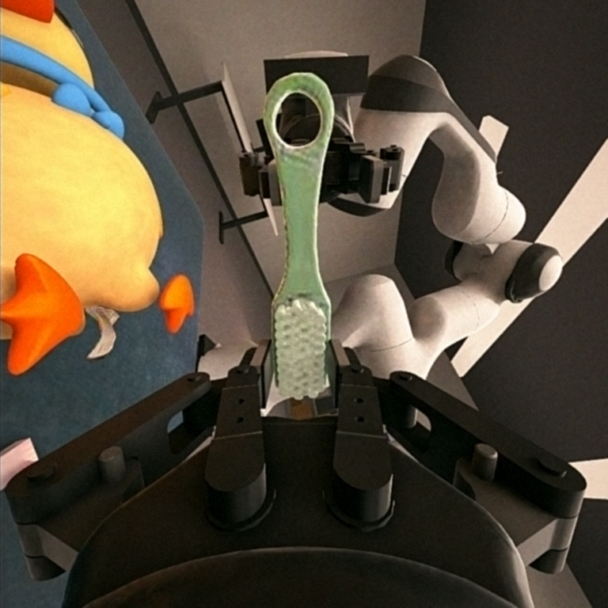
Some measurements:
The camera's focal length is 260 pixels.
**Question:** From where the camera is, is the surface at (408,439) the more distant one compared to the light green brush near (308,303)? Answer yes or no.
**Answer:** No

**Question:** Tell me the distance from the viewpoint to the surface at (13,273).
**Answer:** 9.9 cm

**Question:** Out of the surface at (505,238) and the surface at (155,410), which one is the farther away?
**Answer:** The surface at (505,238)

**Question:** If you stretched a string from the surface at (55,302) straight to the surface at (285,129), how long would it be?
**Answer:** 26.3 cm

**Question:** The surface at (55,302) — depth?
**Answer:** 9.6 cm

**Question:** Looking at this photo, what's the depth of the surface at (189,481)?
**Answer:** 6.1 cm

